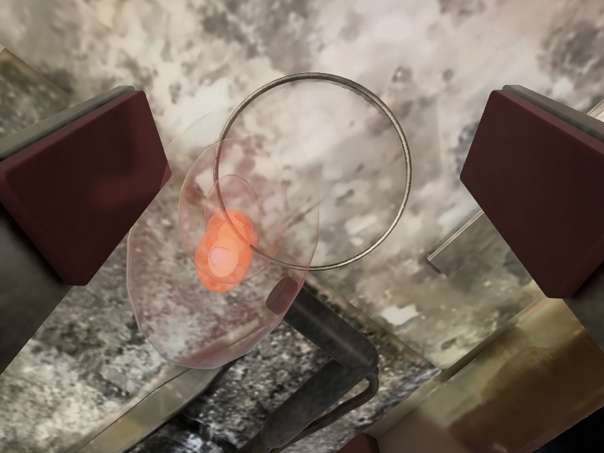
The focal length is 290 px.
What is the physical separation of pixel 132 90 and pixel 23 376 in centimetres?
14.4

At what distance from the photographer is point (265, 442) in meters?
0.126

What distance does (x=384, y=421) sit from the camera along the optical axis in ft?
1.392

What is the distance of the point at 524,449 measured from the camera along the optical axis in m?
0.294

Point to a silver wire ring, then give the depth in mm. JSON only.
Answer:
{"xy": [368, 93], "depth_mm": 83}

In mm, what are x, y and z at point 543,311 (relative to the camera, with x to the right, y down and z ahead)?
(284, 101, 347)

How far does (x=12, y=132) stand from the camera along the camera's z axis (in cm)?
10.0

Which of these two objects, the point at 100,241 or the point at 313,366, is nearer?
the point at 100,241

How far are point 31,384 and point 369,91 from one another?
0.185 m

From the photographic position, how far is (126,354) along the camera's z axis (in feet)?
0.427

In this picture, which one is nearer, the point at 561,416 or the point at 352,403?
the point at 352,403

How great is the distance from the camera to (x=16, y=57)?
0.092 metres

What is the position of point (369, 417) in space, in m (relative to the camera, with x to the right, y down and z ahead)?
(0.032, 0.089, 0.138)

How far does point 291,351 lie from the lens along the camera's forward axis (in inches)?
4.98

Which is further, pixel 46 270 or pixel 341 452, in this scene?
pixel 341 452

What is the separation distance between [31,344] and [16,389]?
1.19 inches

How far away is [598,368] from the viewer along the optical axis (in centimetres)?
28.0

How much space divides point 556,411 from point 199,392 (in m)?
0.353
